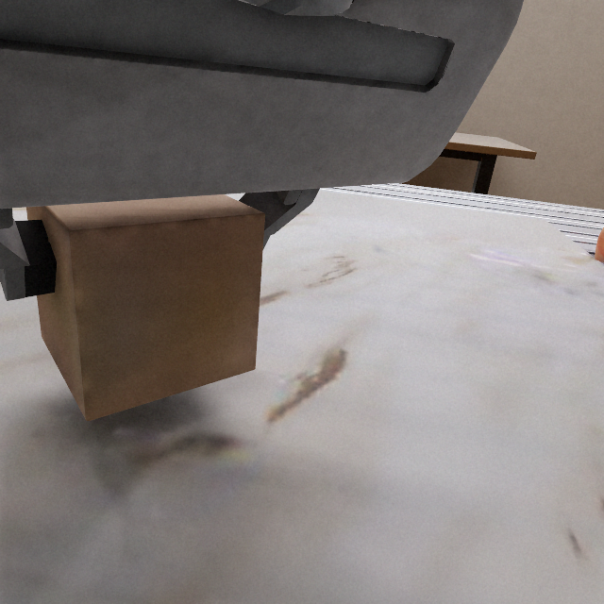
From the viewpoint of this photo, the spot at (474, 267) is 38 centimeters away.
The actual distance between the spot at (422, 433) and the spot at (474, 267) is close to 23 centimeters.
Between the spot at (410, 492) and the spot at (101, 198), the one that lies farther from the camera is the spot at (410, 492).
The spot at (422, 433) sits 18 centimeters from the camera.
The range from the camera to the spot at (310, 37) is 11 centimeters.
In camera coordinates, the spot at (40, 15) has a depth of 8 centimeters.
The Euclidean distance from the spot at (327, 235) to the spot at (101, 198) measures 32 centimeters.
